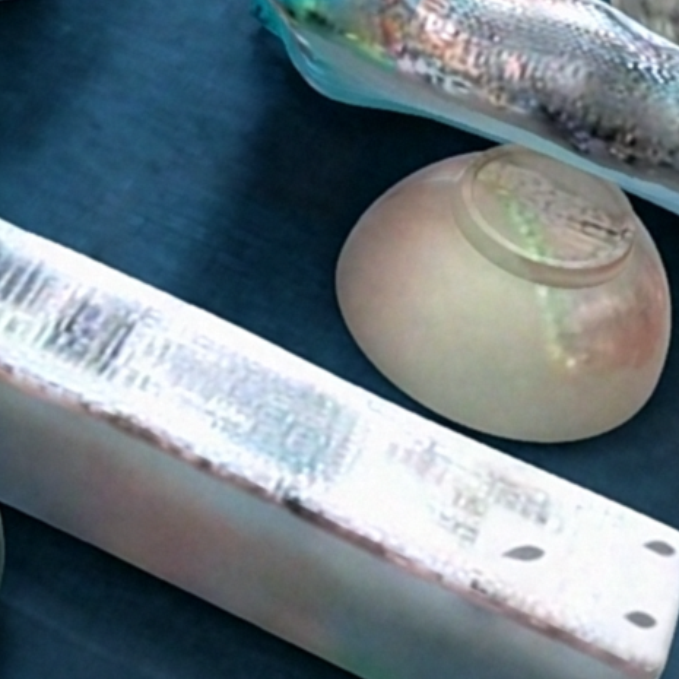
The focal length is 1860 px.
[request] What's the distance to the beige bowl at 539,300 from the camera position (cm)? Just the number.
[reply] 59.9
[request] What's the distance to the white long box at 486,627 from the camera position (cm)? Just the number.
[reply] 49.8
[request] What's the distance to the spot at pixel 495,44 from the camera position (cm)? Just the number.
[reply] 58.1
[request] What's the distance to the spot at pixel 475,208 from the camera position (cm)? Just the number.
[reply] 60.6
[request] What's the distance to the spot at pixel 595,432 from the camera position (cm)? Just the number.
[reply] 62.6
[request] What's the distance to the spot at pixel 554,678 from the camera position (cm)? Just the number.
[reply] 50.2
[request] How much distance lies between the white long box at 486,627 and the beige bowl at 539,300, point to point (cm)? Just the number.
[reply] 13.8
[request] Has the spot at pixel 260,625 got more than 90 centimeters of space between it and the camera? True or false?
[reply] false
